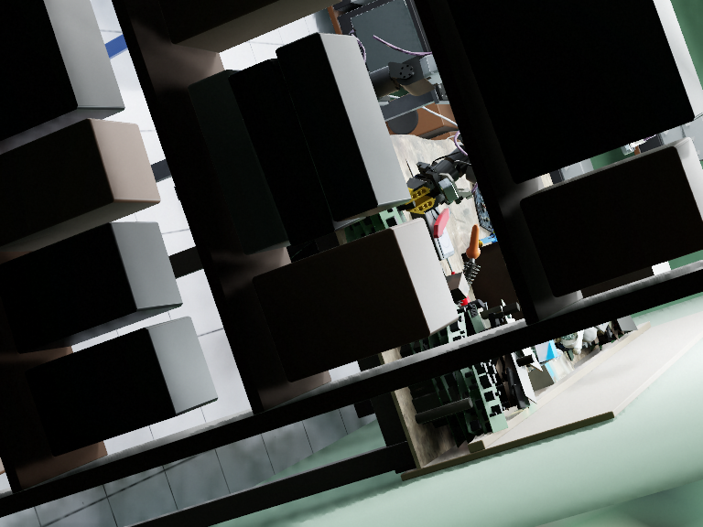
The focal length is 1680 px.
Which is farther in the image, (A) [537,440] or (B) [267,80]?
(A) [537,440]

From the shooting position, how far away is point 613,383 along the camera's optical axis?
12.571 feet

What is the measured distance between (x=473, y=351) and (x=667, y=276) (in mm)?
297

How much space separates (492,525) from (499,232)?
18.31 inches

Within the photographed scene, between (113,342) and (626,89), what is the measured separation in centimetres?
92.8

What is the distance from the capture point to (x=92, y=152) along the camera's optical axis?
8.928 ft

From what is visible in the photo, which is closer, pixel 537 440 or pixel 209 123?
pixel 209 123

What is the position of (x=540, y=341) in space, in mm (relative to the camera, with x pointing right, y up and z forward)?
(267, -110, 2373)

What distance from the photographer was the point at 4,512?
270.7cm

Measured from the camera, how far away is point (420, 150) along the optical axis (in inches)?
162.89

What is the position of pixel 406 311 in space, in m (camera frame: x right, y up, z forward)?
(0.084, -0.073, 2.552)

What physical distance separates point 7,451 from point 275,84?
731 mm

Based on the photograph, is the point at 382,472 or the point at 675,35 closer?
the point at 675,35

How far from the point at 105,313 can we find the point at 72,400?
0.160m

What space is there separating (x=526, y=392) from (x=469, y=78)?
4.415 ft

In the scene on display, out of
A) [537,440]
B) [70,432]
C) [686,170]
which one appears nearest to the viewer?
[686,170]

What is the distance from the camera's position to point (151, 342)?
8.906 feet

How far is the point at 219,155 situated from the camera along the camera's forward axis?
8.653 feet

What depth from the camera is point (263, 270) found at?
269.2 cm

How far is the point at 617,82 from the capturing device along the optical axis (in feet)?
7.892

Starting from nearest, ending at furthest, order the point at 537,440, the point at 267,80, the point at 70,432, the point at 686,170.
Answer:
the point at 686,170 → the point at 267,80 → the point at 70,432 → the point at 537,440

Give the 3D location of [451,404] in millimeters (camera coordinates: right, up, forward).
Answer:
(208, -293, 3487)

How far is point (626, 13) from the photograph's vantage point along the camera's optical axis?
7.828 ft
